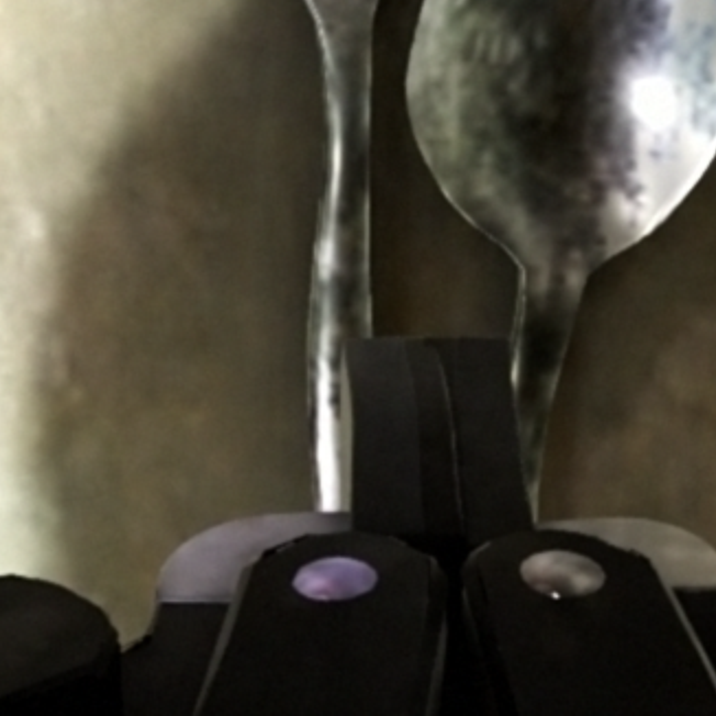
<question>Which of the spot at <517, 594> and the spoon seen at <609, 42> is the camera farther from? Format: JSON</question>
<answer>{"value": "spoon seen at <609, 42>"}</answer>
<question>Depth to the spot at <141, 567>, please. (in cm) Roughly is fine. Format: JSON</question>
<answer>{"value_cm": 23}</answer>
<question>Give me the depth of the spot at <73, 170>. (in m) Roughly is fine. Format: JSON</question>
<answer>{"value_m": 0.21}</answer>
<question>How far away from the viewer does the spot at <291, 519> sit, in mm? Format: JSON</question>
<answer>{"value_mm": 119}</answer>
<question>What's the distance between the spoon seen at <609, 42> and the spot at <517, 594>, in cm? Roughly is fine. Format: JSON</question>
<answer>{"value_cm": 12}</answer>
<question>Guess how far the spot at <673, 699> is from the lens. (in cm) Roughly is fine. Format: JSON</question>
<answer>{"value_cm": 9}</answer>
